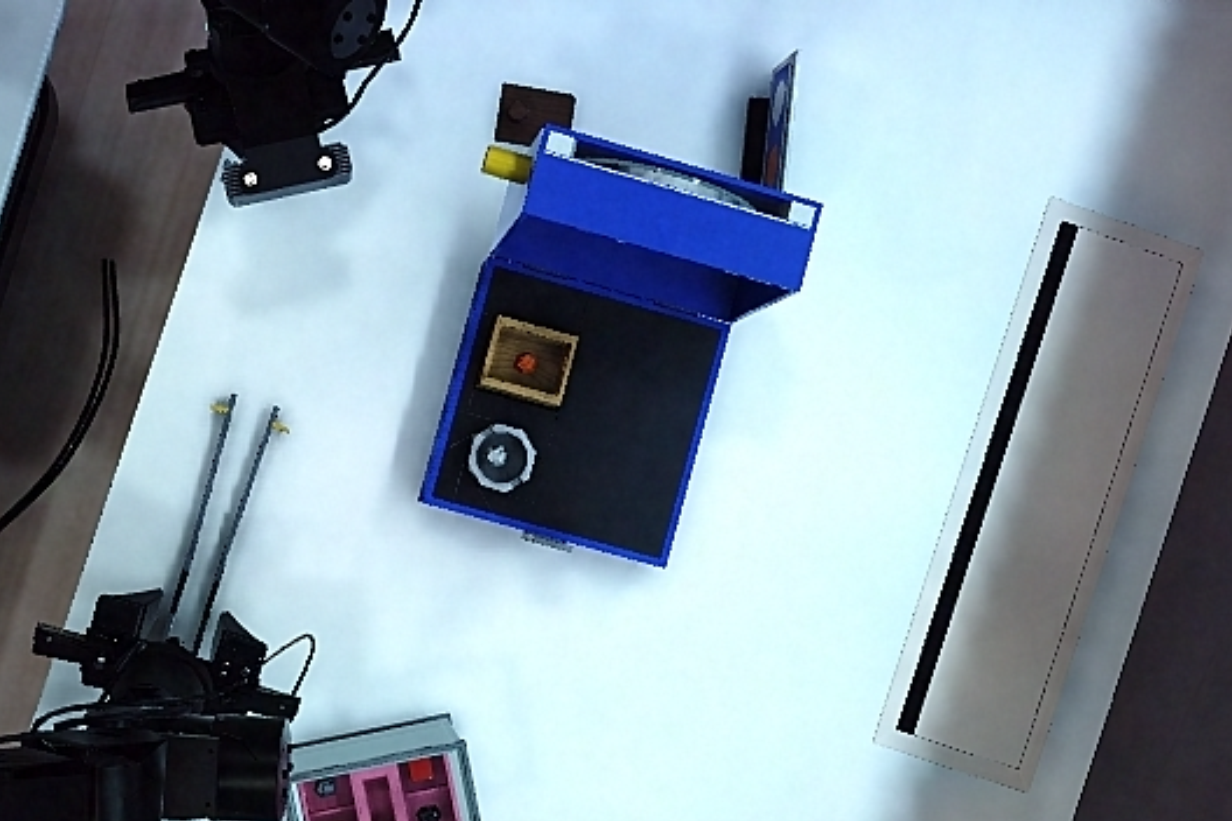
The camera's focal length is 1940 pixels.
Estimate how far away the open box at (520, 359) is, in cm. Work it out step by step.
Actual size ≈ 5.6 cm
Endpoints: (485, 350), (568, 372)
Size in the image = √((568 − 485)² + (372 − 350)²) = 86 px
Distance = focal length × actual size / size in the image = 1940 × 5.6 / 86 = 126.3 cm
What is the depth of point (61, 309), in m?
2.033
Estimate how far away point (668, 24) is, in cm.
132.8
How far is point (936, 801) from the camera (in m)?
1.354
